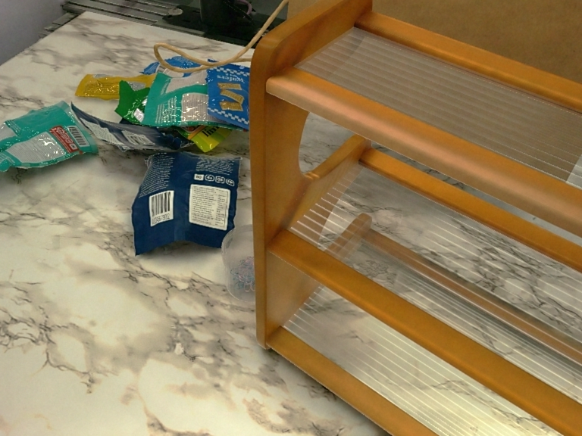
Query: Range to the point at (102,422), in mm?
Result: 413 millimeters.
Query: distance camera the blue snack bag at (194,202)
Use mm.
Result: 534 millimeters.
Query: How far away from the viewer does the small round jar at (241,291) sit, in mm?
Result: 487 millimeters.
Query: 300 millimeters: is the teal candy bag at (38,141) farther than that from the camera? (yes/no)
Result: Yes.
Query: What's the camera depth reading for the point at (378,296), in mm?
Result: 319 millimeters.
